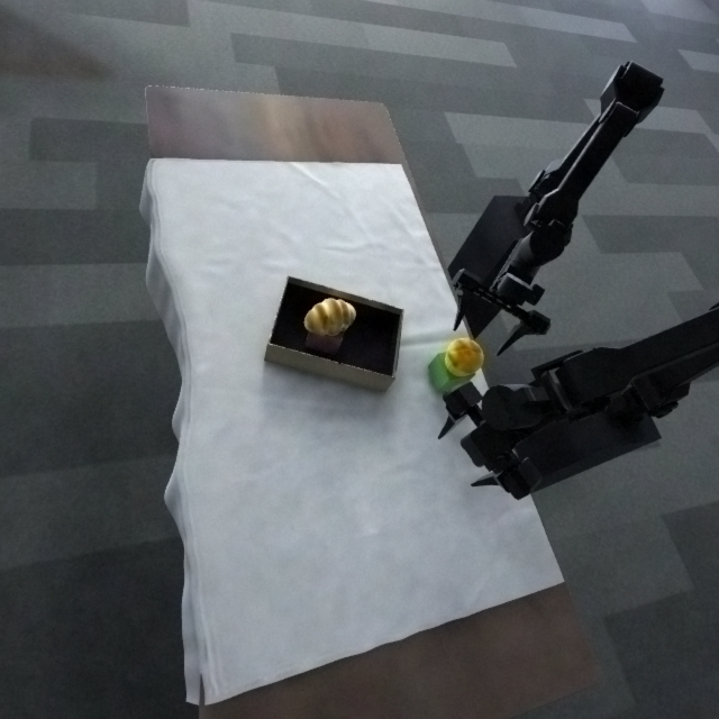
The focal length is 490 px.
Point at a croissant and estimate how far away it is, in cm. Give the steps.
Pixel: (327, 322)
Opposite edges: (314, 333), (345, 302)
Span in pixels = sqrt((345 - 314)^2 + (333 - 302)^2) = 44 px
Physical span: about 7.9 cm
Distance from the camera = focal length * physical span / span in pixels = 490 * 7.9 / 44 = 88.0 cm
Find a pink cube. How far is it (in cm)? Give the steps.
Pixel: (325, 342)
Opposite edges: (307, 334), (340, 343)
Span in pixels = sqrt((340 - 307)^2 + (343 - 334)^2) = 34 px
Physical span: about 6.2 cm
Distance from the camera = focal length * physical span / span in pixels = 490 * 6.2 / 34 = 89.4 cm
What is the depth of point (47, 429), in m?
1.478
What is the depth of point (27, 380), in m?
1.529
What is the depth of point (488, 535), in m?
0.869
